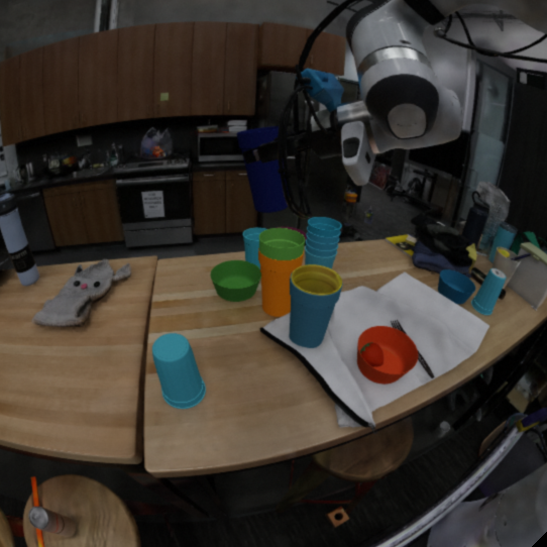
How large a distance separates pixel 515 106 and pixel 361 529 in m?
2.259

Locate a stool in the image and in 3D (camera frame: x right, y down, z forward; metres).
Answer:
[364,465], at (0.244, 0.508, 0.572)

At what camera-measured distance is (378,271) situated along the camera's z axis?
76.6 cm

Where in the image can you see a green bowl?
[245,277]

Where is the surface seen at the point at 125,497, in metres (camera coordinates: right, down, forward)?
(-0.671, 1.072, 0.851)

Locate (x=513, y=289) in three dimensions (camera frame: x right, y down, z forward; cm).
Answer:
(84.2, 7.1, 70.3)

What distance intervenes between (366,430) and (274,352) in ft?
0.734

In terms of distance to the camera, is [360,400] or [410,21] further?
[360,400]

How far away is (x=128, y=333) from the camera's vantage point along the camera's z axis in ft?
1.659

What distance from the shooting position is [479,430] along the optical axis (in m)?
1.202

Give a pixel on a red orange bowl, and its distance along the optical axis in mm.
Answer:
[393,350], 502 mm

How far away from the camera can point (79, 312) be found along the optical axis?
500mm

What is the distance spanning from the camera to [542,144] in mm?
824

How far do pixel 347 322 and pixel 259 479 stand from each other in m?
1.027

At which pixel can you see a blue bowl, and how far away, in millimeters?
(462,285), 686 millimeters

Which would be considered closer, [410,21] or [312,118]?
[410,21]

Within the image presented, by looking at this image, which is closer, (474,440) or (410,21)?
(410,21)

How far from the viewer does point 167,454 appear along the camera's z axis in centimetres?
31.6

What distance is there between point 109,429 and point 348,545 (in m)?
1.226

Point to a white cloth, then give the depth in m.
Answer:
[417,312], 0.583 m

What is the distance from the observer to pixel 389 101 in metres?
0.228

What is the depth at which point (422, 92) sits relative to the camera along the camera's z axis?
20.7cm
